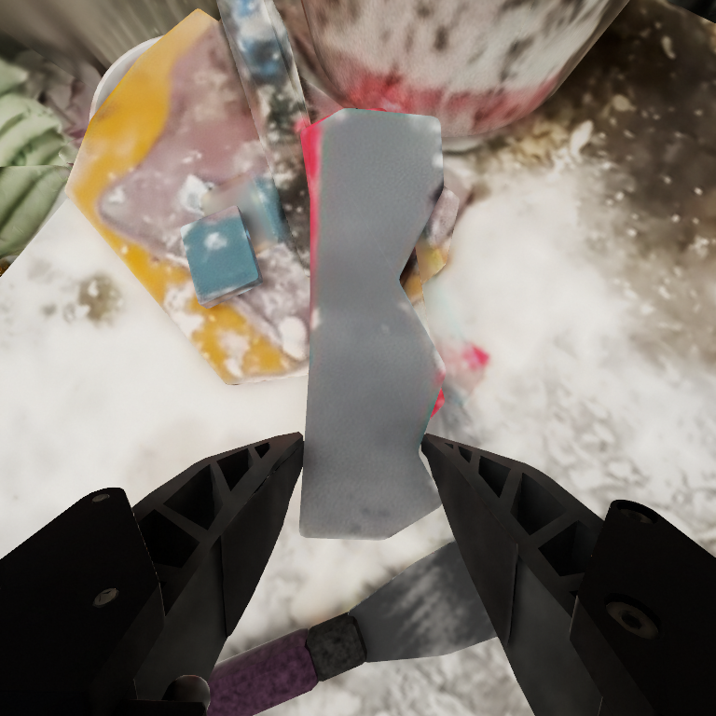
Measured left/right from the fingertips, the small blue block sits 7.0 centimeters left.
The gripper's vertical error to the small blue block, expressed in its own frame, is 7.8 centimeters up.
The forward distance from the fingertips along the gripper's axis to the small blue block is 4.9 centimeters.
